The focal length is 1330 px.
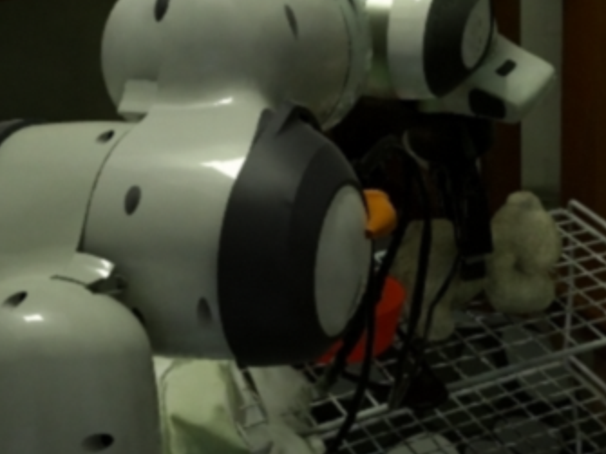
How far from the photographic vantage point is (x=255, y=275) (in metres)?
0.555

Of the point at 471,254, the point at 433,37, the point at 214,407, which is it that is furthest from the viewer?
the point at 471,254

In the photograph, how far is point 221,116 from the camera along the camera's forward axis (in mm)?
609

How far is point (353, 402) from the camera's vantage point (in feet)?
2.309

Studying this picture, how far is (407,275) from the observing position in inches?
45.03

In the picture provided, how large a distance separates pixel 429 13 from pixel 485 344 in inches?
33.96

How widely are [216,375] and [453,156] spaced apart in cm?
26.3

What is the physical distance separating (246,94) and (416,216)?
1.444 metres

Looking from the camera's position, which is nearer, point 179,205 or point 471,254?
point 179,205

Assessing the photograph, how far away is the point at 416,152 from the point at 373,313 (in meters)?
0.434

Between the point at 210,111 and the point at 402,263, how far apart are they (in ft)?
1.841

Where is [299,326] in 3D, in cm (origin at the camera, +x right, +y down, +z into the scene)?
(-0.1, 4.2, 56.5)

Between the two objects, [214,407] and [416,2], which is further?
[214,407]

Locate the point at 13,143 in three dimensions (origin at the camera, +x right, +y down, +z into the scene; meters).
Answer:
(-0.134, -0.039, 0.620)

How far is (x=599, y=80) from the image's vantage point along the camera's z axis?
1514 millimetres

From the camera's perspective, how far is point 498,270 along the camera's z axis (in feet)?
3.780

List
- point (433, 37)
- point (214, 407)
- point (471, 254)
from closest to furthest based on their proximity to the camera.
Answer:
point (433, 37) → point (214, 407) → point (471, 254)

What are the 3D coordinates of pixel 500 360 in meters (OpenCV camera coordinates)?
(0.255, 0.173, 1.704)

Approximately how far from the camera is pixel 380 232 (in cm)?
59.9

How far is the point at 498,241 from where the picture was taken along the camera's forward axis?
116.1cm

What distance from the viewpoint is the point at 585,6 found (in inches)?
59.26

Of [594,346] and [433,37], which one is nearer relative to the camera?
[433,37]

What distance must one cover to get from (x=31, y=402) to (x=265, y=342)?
0.108m
